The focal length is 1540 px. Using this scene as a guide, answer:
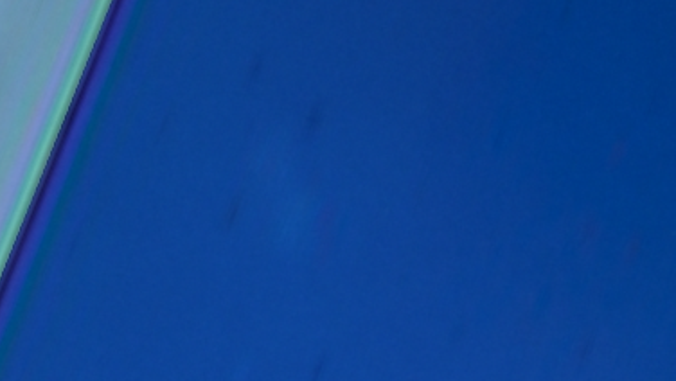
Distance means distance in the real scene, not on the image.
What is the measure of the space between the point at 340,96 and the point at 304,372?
0.122 feet

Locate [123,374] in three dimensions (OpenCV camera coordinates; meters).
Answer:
(-0.028, 0.024, 0.201)

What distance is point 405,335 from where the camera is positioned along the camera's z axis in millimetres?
203

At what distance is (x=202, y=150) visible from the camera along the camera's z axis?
205 mm

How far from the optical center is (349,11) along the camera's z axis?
0.208 metres

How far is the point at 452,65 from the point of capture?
20.8cm

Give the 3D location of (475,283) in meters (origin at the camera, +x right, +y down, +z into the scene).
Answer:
(0.018, 0.012, 0.204)

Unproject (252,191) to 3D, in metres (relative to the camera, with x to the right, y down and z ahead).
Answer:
(-0.011, 0.000, 0.205)

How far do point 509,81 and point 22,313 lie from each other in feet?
0.235

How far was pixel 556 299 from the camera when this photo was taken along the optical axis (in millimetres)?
204

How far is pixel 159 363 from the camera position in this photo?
7.92 inches

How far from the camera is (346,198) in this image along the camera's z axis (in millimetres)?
205

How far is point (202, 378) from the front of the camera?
201 mm

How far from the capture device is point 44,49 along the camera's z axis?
206 mm
